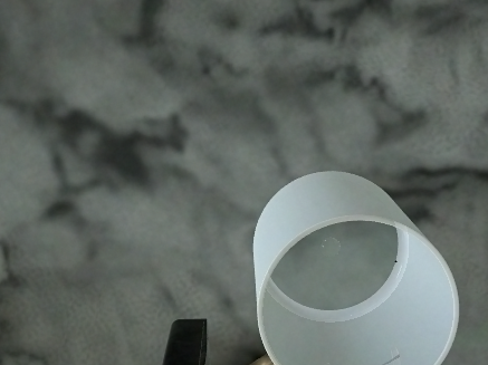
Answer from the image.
### For this frame, decide whether the end effector is aligned with the spot at pixel 82,284 to within 1.7 in. True or false?
False

### fingertips to the white plastic scoop, forward component along the approach axis only (inches)? Number only.
1.9

### How far does the spot at pixel 61,337 sit to either side of the jaws (inches)? Number only. Positive means right.
-3.4

### If the gripper moves 5.5 in in the direction it points, is it still short of the spot at pixel 61,337, or not? True or false?
False

